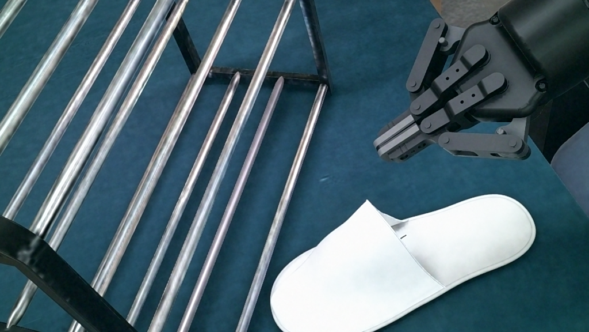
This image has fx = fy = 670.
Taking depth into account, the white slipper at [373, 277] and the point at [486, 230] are 5.3 in apart.
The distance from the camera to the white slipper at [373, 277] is 24.9 in.
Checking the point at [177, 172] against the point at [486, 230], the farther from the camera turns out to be the point at [177, 172].
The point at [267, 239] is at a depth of 27.4 in.
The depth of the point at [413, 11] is 34.9 in.
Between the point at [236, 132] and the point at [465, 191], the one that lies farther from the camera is the point at [465, 191].
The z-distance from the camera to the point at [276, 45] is 25.0 in.
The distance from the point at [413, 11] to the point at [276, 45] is 12.5 in.
